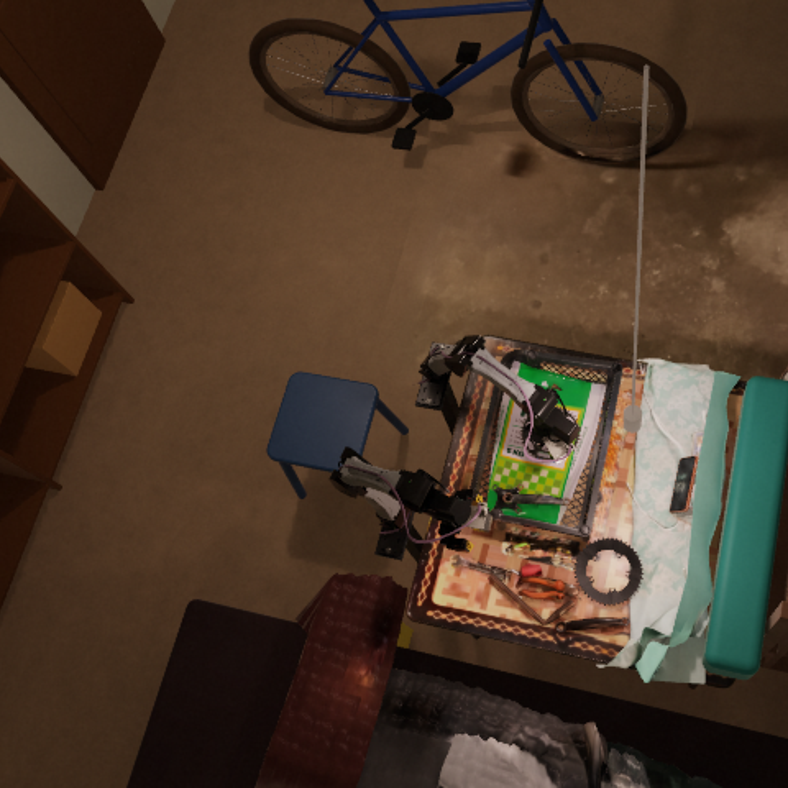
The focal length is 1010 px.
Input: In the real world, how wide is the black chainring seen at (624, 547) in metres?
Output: 0.17 metres
